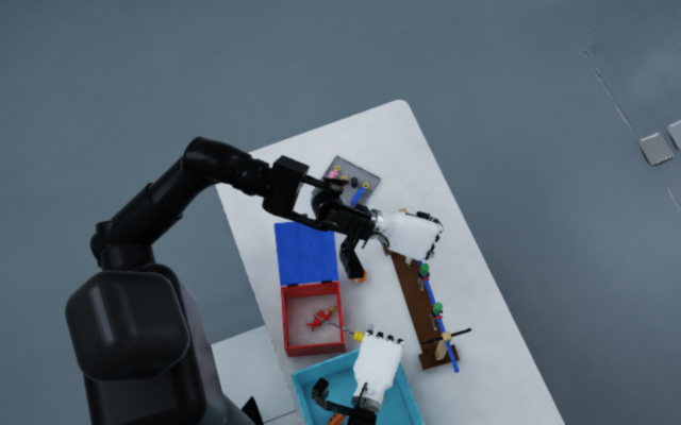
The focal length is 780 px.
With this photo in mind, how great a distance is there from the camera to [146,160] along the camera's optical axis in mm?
2782

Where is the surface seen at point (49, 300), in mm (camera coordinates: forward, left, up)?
(2593, 967, -292)

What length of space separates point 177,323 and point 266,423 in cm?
124.2

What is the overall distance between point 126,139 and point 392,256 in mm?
1381

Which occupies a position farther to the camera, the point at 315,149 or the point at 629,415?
the point at 629,415

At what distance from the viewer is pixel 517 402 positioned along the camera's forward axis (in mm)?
1698

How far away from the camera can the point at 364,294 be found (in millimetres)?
1804

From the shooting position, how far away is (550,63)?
9.439 feet

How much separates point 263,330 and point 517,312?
2.685ft

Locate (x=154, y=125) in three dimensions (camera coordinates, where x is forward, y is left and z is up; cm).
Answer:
(283.6, 67.5, 31.5)

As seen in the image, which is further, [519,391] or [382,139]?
[382,139]

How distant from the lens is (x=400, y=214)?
57.70 inches

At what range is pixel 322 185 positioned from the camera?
138.8 cm

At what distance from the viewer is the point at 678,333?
2.474 metres

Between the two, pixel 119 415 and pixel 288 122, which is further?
pixel 288 122

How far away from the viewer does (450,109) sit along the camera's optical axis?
110.88 inches

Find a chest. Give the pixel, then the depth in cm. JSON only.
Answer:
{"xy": [305, 265], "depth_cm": 172.3}

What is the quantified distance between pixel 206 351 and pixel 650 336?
5.180ft
